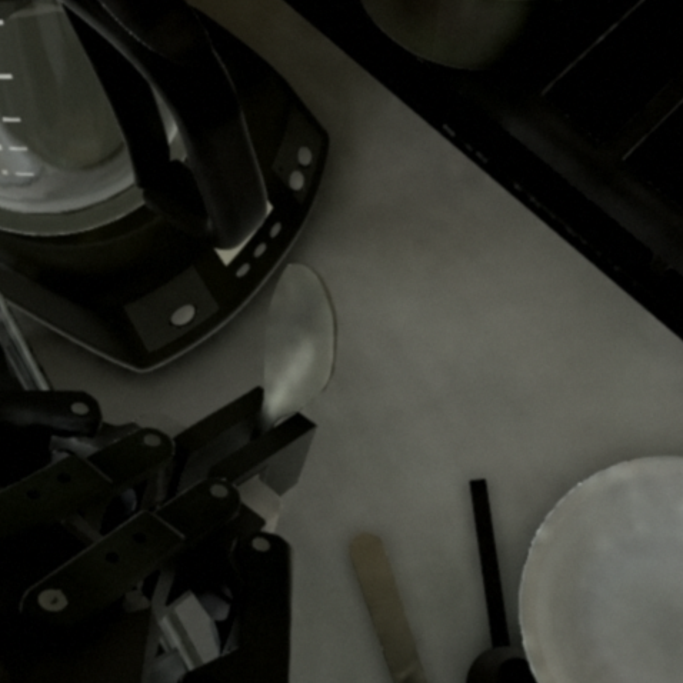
<question>Pick the farther one: the spoon at column 286, row 380 or the white bowl at column 630, row 629.</question>
<answer>white bowl</answer>
<question>Report the depth value at the glass coffee carafe at column 32, row 67. Answer in cm. Just the number.</question>
<answer>49.9</answer>
<question>Seen from the camera, which is farther off, the point at column 662, row 285 or the point at column 233, row 243?</question>
<answer>point at column 662, row 285</answer>
<question>How much distance separates the camera from the point at column 255, row 382? Answer in cm. Just the number.</question>
<answer>60.8</answer>
<question>From the glass coffee carafe at column 32, row 67, how far is the spoon at column 286, row 380? Answer in cm. Just the number.</question>
<answer>22.9</answer>
<question>Tell me the distance between the camera and the point at column 317, row 195. Answer in cm. Just the number.</question>
<answer>64.7</answer>
<question>If you measured from the camera, would the point at column 209, row 489 or the point at column 532, row 223 be closer?</question>
<answer>point at column 209, row 489</answer>
